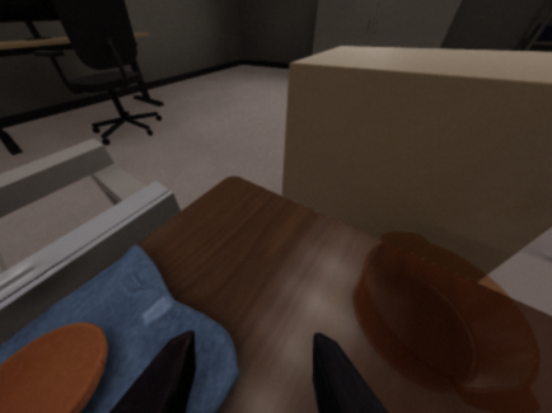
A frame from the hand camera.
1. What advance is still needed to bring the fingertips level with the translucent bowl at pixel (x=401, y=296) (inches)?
2.5
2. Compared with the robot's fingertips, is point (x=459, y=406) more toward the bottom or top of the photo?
bottom
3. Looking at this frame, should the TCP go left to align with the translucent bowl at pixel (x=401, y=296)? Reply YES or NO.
NO
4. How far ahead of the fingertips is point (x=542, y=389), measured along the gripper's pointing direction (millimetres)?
22
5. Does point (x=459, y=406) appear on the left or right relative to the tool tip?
right
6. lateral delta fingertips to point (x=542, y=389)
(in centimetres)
right: 17.2
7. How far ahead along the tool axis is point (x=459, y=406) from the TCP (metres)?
0.018
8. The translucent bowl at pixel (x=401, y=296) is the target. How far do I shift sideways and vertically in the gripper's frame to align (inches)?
right: 4.6, down: 0.7
